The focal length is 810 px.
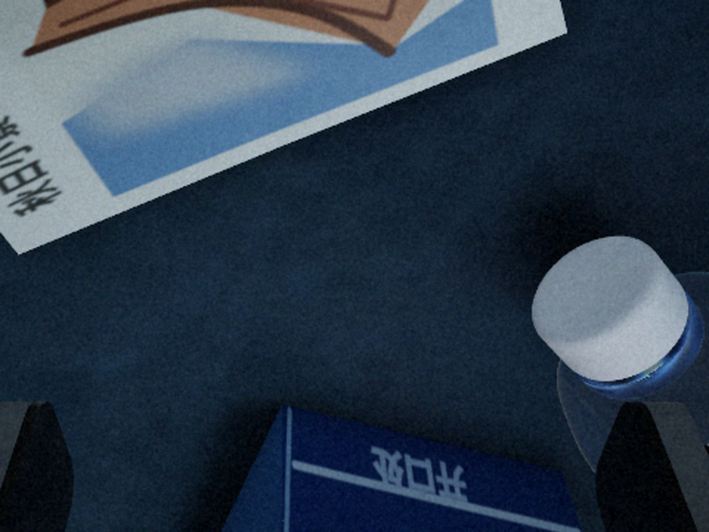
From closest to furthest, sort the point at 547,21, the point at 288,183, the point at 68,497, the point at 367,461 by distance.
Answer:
the point at 68,497
the point at 547,21
the point at 288,183
the point at 367,461

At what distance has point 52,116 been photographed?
184 millimetres

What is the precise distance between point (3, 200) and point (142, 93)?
47 mm

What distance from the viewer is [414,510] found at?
0.233 metres

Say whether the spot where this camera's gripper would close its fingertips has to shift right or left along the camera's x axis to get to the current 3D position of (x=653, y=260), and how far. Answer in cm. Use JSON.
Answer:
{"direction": "right", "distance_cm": 6.9}

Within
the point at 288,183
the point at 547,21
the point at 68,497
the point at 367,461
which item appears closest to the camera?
the point at 68,497

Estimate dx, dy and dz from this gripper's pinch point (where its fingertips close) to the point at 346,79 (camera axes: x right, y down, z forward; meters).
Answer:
(0.001, -0.065, 0.066)

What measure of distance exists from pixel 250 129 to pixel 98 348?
84 mm

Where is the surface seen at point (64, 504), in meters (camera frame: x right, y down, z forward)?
(-0.041, 0.034, 0.114)

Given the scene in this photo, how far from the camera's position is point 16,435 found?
0.100 metres

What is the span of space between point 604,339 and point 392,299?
64 mm

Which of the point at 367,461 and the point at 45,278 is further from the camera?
the point at 367,461

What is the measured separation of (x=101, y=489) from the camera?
0.265m

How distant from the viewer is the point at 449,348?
0.237 meters

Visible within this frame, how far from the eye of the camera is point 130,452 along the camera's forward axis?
25.6cm

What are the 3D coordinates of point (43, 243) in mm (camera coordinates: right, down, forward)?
(-80, -6, 204)

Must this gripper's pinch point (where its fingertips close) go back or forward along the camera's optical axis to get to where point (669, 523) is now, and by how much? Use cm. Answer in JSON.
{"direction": "back", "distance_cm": 1.9}

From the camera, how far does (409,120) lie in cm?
19.3

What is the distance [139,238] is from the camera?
0.208 m

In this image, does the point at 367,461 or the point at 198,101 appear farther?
the point at 367,461

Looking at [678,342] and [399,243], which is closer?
[678,342]

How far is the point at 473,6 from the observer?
17.5 cm

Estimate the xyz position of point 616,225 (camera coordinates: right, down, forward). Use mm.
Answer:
(68, -11, 215)

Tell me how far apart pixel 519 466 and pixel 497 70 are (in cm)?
13.6

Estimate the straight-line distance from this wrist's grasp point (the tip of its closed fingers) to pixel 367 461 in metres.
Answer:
0.128

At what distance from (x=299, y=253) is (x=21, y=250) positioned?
0.236 ft

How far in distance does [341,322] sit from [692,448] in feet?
0.440
